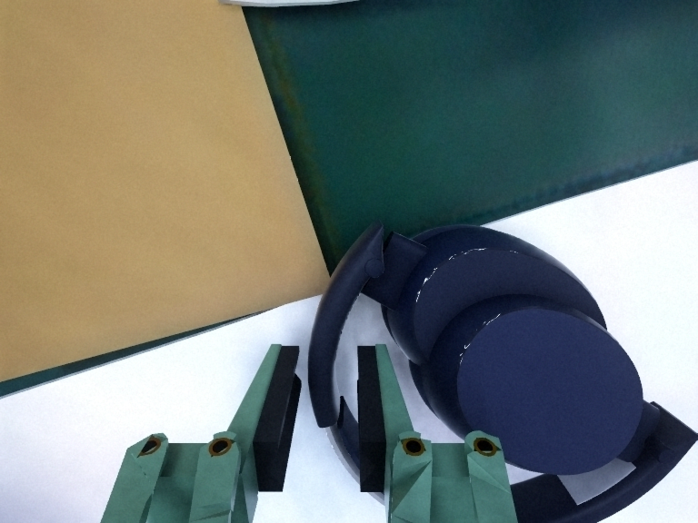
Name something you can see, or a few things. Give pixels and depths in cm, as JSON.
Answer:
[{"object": "dark headphones", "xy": [589, 437], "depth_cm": 14.8}]

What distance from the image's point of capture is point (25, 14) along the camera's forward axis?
0.144m

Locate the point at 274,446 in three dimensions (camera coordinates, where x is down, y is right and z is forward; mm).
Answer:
(55, -22, 107)

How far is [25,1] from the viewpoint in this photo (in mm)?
143

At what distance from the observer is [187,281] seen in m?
0.167

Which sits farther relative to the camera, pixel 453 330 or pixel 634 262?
pixel 634 262

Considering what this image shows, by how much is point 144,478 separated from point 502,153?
0.623ft

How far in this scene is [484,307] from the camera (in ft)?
0.455

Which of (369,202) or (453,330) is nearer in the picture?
(453,330)

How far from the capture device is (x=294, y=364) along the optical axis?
14.1 centimetres

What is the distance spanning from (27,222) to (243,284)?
3.73 inches

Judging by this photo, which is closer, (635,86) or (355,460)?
(355,460)

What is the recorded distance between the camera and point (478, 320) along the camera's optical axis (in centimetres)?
13.6

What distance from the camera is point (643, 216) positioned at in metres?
0.186

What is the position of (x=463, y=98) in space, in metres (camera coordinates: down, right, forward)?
(-0.079, 0.055, 0.173)

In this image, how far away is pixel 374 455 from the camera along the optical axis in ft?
0.356

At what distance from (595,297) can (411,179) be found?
4.61 inches

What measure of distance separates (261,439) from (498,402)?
8.9 cm
